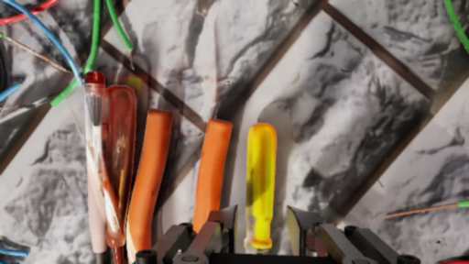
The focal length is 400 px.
The lateral offset of the blue wire @ (x=36, y=21) from the gripper fingertips is 5.2 in to the left.
The lateral offset of the green wire @ (x=112, y=12) from the gripper fingertips is 3.5 in to the left.
The lateral offset of the point at (x=102, y=91) from the gripper fingertips is 3.7 in to the left.
The lateral offset of the point at (x=465, y=44) from the gripper fingertips is 4.6 in to the right.
The lateral offset of the point at (x=101, y=83) from the gripper fingertips is 3.7 in to the left.
The axial distance from the jaws to the green wire @ (x=112, y=12) is 0.3 in.
The gripper, to aim squarely at the green wire @ (x=112, y=12), must move in the image up.
